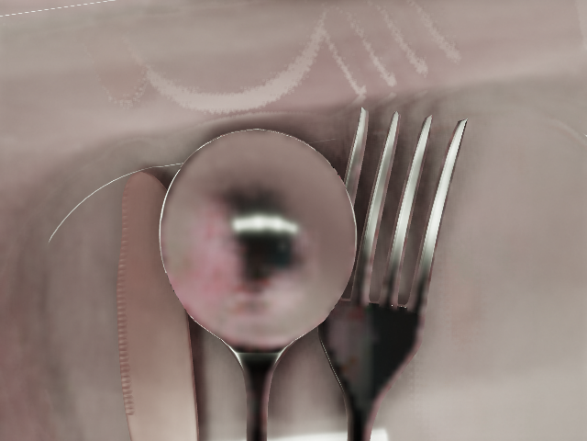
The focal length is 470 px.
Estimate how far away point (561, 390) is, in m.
0.11
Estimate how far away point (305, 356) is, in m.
0.10
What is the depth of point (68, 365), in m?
0.10
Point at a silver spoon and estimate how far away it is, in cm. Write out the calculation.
Pixel: (257, 243)
Endpoints: (189, 314), (356, 232)
Size in the image = √((356 - 189)² + (314 - 232)²) = 186 px
Real size ≈ 3.6 cm
Distance = focal length · real size / size in the image = 470 · 3.6 / 186 = 9.1 cm
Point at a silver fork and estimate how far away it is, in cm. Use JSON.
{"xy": [371, 355], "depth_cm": 10.1}
